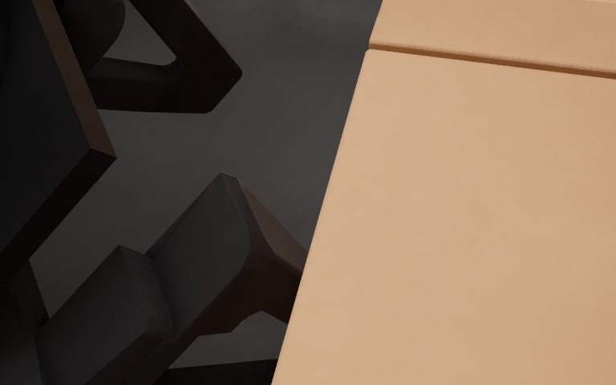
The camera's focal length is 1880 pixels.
**Question:** Could you estimate how far the point at (226, 258) is from the camera?
**Answer:** Approx. 32.3 cm.

**Question:** Relative to the camera, is the point at (601, 54) nearer than the point at (428, 363)? (Y/N)
**Answer:** N.

**Question:** Give me the range from the camera to the point at (461, 370).
**Answer:** Approx. 26.9 cm.

**Question:** Can you tell if the point at (195, 77) is closer to the camera than the point at (388, 305)? (Y/N)
**Answer:** N.

